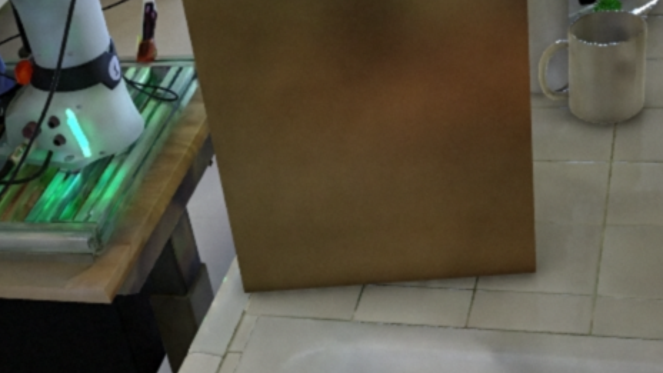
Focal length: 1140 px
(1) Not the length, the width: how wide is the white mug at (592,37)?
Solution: Just about 11.6 cm.
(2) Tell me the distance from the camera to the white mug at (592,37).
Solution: It's 129.9 cm away.
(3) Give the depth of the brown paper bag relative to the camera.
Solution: Approximately 98.4 cm.
